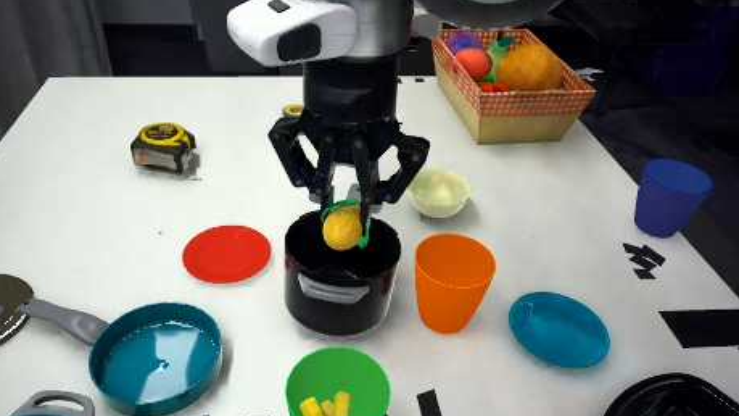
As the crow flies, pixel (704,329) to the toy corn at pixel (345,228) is 40.6 centimeters.
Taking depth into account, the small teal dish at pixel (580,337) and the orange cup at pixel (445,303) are 15.4 centimeters apart.
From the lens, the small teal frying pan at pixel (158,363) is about 52.1 centimeters away.
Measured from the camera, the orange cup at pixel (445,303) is 53.7 centimeters away.
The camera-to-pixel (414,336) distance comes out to 57.3 centimeters.
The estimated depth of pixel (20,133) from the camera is 82.9 centimeters.
